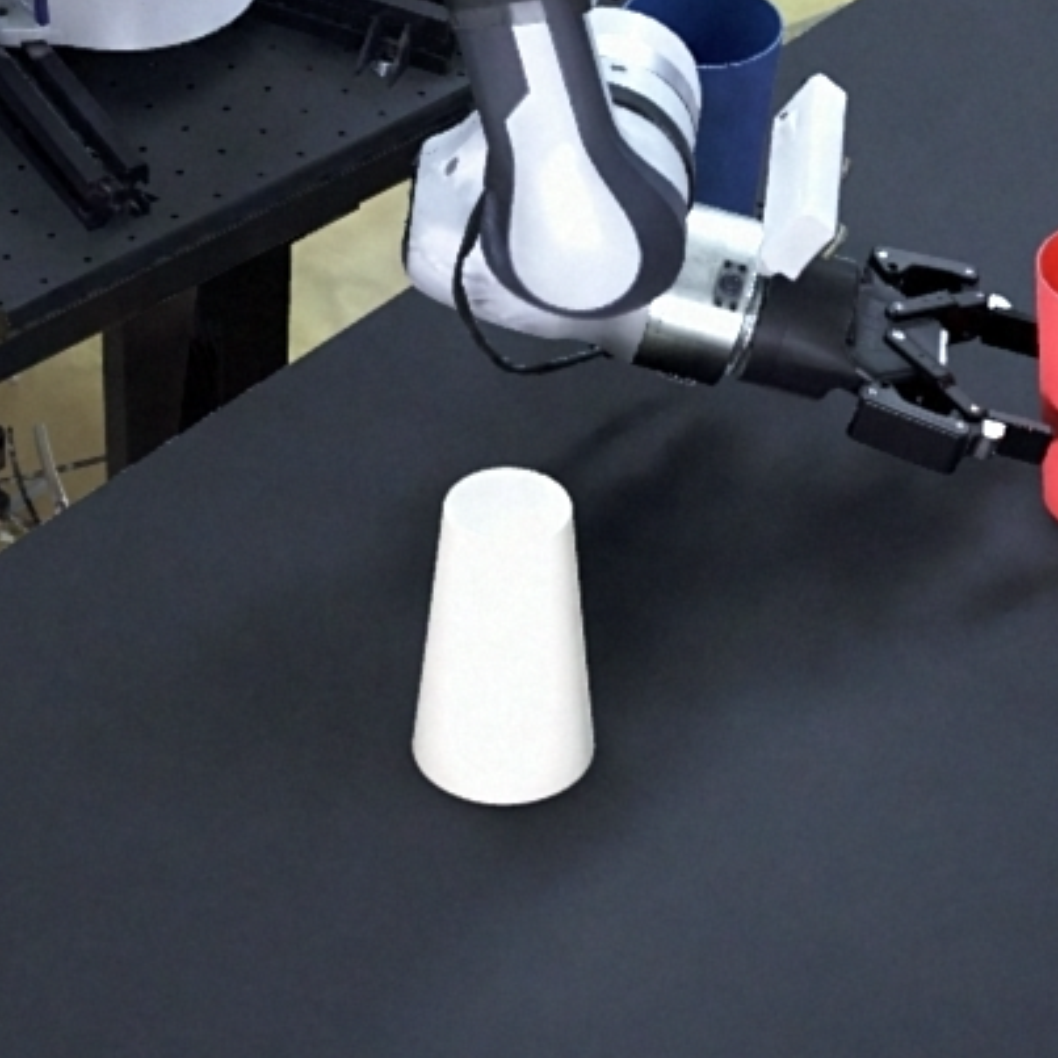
Grasp planning: width of the white cup at 505,673? Reply in plain English.
I'd estimate 7 centimeters.
Determine the length of the white cup at 505,673. Reply in plain English.
About 16 centimeters, I think.
depth of the white cup at 505,673
Reply in plain English.
285 centimeters or so.
